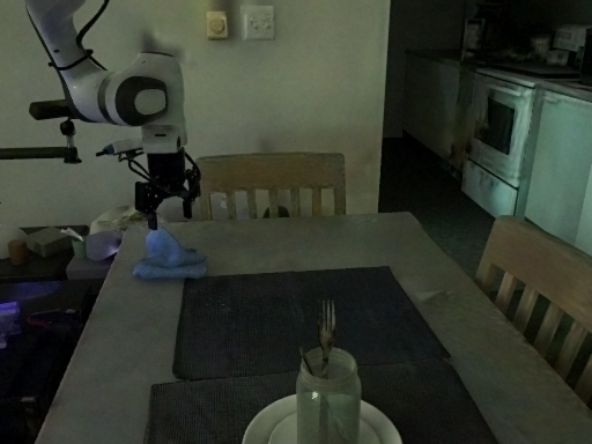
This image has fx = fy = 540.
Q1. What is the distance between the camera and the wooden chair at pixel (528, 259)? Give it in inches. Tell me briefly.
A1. Approximately 40.7 inches.

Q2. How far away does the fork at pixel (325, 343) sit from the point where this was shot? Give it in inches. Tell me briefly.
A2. 25.2 inches.

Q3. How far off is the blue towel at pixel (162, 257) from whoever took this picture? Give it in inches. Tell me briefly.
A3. The depth is 45.4 inches.

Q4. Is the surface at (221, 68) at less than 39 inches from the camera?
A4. no

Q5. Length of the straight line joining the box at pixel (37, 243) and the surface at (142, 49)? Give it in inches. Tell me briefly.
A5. Looks like 31.8 inches.

